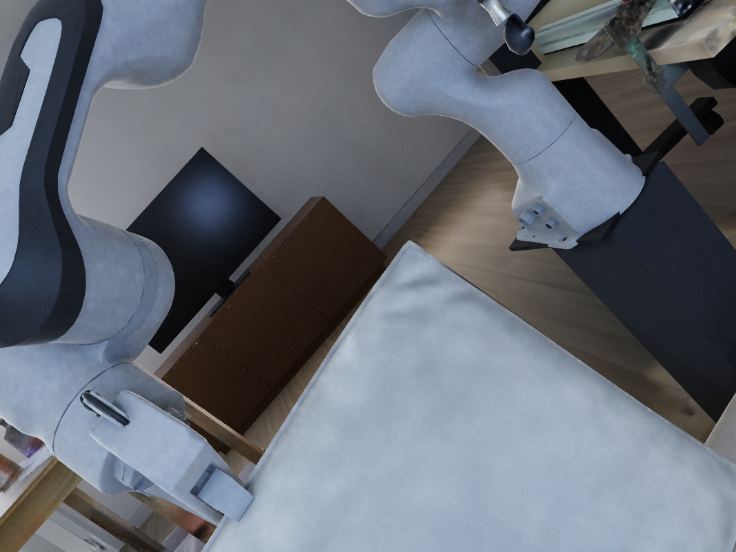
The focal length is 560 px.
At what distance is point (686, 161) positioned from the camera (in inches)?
75.36

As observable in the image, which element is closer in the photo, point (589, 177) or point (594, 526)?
point (594, 526)

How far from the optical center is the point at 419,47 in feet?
2.40

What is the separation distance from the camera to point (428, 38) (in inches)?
28.53

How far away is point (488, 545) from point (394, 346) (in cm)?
14.8

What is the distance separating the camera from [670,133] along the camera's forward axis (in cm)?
183.9

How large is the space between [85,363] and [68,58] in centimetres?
21.9

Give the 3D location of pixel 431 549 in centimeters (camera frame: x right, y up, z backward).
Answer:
(3.9, -16.8, -34.5)

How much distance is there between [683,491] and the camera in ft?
1.40

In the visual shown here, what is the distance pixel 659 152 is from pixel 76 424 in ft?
2.67

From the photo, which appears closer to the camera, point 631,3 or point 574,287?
point 631,3

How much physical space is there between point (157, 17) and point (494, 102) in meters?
0.46

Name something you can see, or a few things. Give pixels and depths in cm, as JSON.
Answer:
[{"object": "mug", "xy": [1, 480], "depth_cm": 123.4}]

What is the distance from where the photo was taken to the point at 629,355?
4.925 feet

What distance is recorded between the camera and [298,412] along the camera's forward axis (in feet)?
1.36

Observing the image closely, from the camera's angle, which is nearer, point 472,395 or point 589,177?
point 472,395

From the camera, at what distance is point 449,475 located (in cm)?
37.1

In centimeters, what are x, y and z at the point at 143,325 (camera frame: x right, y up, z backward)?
(-18.0, -4.0, -44.2)
